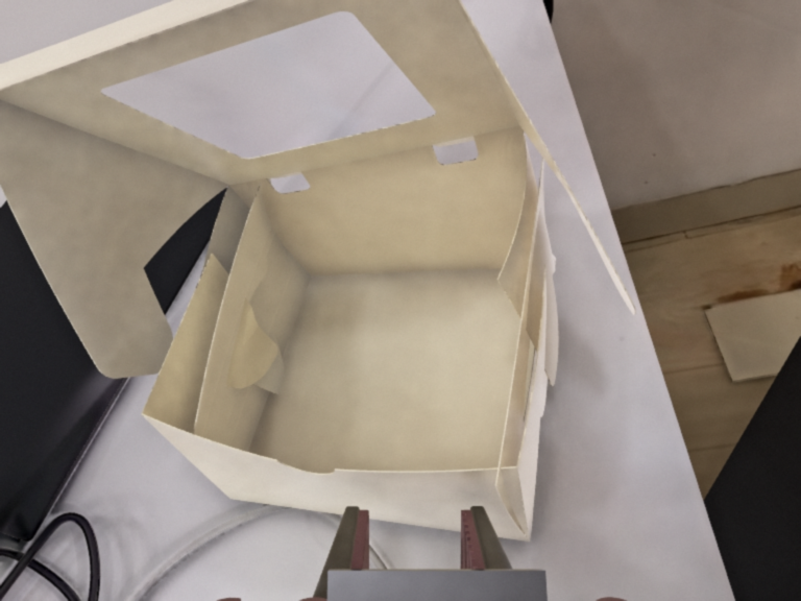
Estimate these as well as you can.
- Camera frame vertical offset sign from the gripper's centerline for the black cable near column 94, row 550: down
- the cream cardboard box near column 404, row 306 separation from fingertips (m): 0.138
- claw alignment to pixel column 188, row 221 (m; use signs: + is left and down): +0.133, -0.098
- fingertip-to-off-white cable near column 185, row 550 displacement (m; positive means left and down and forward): +0.095, +0.039, +0.070
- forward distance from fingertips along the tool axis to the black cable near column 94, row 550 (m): 0.063
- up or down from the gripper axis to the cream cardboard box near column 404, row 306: up
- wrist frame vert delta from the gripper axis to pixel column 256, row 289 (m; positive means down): -0.067
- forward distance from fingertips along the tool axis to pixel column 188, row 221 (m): 0.210
